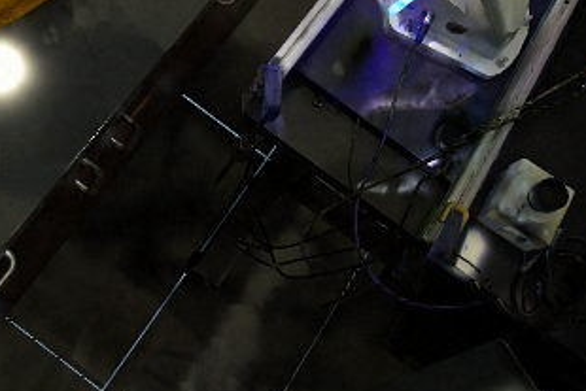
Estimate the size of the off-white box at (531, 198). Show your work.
Physical size ≈ 9.3 cm
Opposite edges: (505, 237), (548, 173)
Size in pixels = √((548 − 505)² + (237 − 173)²) = 77 px
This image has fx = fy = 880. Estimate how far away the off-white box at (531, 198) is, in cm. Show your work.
Depth = focal length × physical size ÷ size in pixels = 880 × 9.3 ÷ 77 = 106.3 cm
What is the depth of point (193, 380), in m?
1.735
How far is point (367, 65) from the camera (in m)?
1.114
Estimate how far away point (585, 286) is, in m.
1.060
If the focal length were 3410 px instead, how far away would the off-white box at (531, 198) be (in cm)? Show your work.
Depth = focal length × physical size ÷ size in pixels = 3410 × 9.3 ÷ 77 = 411.9 cm
